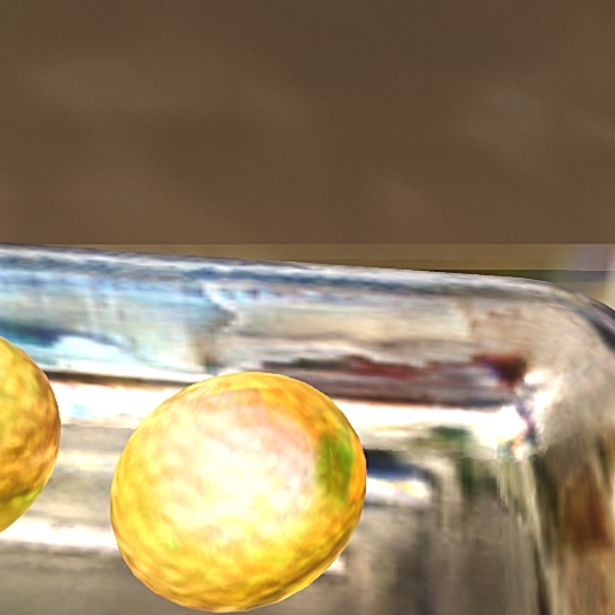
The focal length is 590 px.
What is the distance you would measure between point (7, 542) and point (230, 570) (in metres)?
0.083

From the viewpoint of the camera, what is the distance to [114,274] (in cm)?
16.2

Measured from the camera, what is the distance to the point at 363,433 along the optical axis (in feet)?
0.568

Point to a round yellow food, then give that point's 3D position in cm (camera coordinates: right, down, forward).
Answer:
[234, 453], at (-1.4, 2.9, 11.8)

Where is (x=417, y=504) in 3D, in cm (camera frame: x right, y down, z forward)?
(3.1, 5.5, 16.2)

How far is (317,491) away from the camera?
0.121 m

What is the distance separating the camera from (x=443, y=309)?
0.152 metres

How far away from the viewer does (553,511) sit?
150 millimetres

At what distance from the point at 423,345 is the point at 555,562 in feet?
0.209

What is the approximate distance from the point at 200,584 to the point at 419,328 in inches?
3.19

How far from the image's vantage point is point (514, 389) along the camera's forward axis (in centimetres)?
16.1

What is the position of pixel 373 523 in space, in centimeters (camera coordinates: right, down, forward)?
(1.9, 6.0, 16.0)

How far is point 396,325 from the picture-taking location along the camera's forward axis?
15.7 cm

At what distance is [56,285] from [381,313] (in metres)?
0.088

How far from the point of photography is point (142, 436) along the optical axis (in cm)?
12.9
